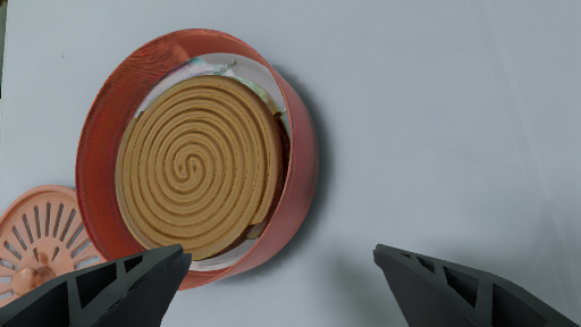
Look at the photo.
> Would the gripper have to move left or right to meet the brown mosquito coil at 173,153? Format: JSON
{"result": "left"}
> Quick check: the pink round box at 299,187 or point 175,94, which is closer to the claw? Format: JSON
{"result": "pink round box at 299,187"}
> How far away from the viewer does the brown mosquito coil at 173,153 sit in metres? Format: JSON
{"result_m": 0.221}
> By how much should the gripper move forward to bring its tips level with point 115,229 in metres? Format: JSON
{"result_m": 0.110}
> Shift needed to aim at point 152,143, excluding any forward motion in metres? Format: JSON Count left and up as positive.
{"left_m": 0.086, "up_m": 0.023}
> Estimate the left/right move needed to align the gripper with point 115,229. In metres, please. Format: JSON Use signs: + is left.
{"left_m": 0.115}
